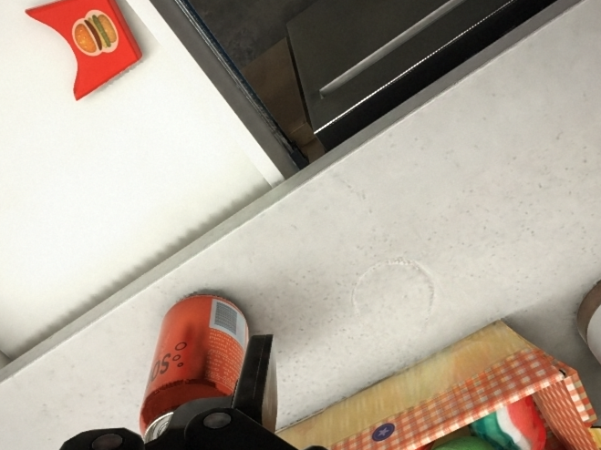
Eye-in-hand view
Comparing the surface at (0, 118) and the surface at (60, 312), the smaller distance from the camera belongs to the surface at (0, 118).
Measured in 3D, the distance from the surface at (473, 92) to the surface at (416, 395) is 221 millimetres.
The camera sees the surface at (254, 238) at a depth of 432 millimetres.
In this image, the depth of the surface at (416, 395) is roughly 440 millimetres.
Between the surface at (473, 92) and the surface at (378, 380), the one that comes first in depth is the surface at (473, 92).
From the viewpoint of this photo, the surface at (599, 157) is 421 millimetres away.
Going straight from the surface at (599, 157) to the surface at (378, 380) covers 241 millimetres.
